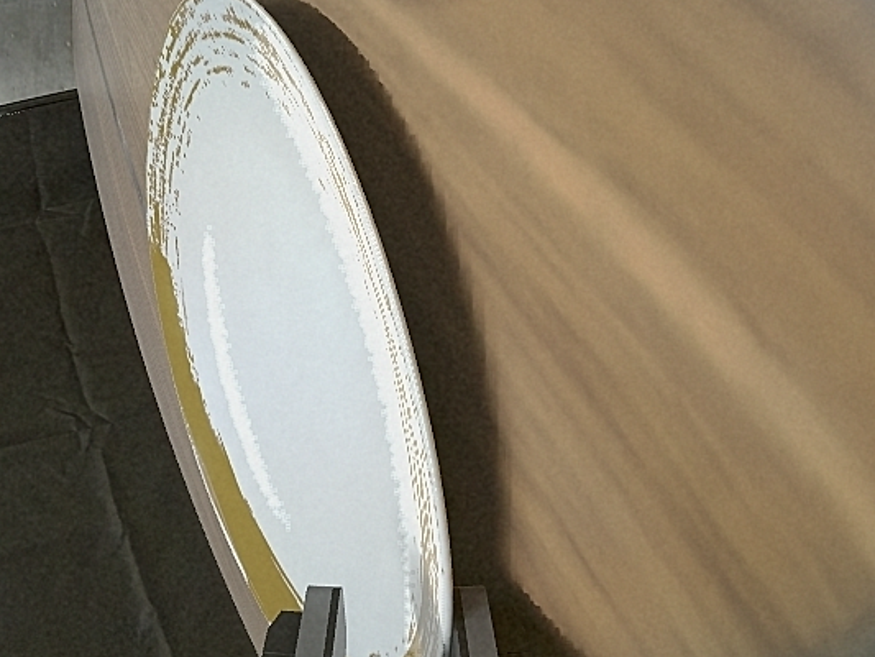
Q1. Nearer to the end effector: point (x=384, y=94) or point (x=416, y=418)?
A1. Point (x=416, y=418)

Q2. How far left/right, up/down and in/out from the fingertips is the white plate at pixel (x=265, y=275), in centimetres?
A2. Left 4.2 centimeters, then up 3.6 centimeters, then forward 10.8 centimeters

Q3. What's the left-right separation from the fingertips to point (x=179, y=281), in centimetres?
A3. Left 10.8 centimeters

